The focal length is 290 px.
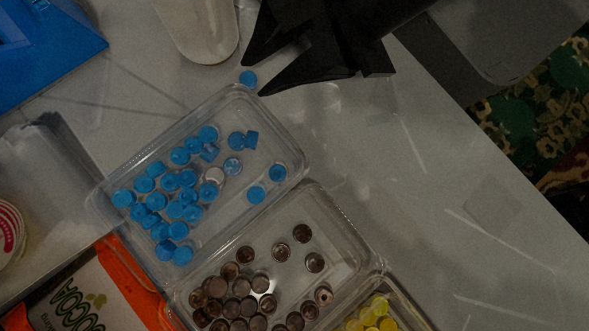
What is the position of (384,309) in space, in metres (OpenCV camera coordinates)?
(0.093, 0.148, 0.297)

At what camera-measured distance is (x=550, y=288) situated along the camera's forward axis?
0.33m

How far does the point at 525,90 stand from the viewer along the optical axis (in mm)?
738

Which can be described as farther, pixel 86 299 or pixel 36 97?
pixel 36 97

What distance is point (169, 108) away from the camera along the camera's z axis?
315 millimetres

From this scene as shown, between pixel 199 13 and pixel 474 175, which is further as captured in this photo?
pixel 474 175

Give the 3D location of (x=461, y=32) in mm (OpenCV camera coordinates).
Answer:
(261, -209, 454)

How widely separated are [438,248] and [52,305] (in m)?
0.39

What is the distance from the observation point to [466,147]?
0.34 meters

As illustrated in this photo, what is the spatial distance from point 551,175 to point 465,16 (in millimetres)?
515

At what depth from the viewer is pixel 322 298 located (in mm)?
294

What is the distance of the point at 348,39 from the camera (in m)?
0.17

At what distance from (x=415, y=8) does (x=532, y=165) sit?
75.1 cm

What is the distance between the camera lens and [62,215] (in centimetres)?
27.6

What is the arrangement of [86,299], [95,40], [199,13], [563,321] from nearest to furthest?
1. [199,13]
2. [86,299]
3. [95,40]
4. [563,321]

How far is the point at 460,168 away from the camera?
339 mm

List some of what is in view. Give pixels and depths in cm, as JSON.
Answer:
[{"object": "dark brown cylinder", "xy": [309, 305], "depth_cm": 29.0}, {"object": "short blue cylinder", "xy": [166, 252], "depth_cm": 28.0}]

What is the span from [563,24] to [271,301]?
61.9 cm
